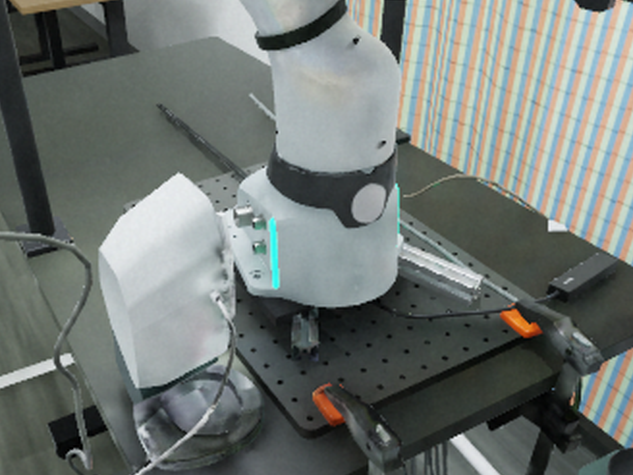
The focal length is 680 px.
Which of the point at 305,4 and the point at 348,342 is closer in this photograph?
the point at 305,4

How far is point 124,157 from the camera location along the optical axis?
104.3 centimetres

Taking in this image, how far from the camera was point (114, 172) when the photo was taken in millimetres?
1000

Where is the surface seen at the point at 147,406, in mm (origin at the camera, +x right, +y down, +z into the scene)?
(-153, 154, 600)

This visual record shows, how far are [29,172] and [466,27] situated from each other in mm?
1180

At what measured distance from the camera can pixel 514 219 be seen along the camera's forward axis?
91.1 centimetres

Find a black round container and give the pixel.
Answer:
[630, 474]

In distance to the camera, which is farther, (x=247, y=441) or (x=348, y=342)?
(x=348, y=342)

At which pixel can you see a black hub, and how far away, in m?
(591, 269), 0.797 m

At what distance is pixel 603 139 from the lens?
4.737 ft

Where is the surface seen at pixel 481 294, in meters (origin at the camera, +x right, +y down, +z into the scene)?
(0.171, 0.062, 0.758)

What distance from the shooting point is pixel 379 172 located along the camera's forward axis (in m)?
0.631

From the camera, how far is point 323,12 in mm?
581

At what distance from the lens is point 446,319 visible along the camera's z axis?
721 millimetres

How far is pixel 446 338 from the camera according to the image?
0.696 meters

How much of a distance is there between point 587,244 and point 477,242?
0.124 metres

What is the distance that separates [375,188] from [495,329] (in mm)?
198

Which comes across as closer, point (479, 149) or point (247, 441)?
point (247, 441)

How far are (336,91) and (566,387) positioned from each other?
0.355m
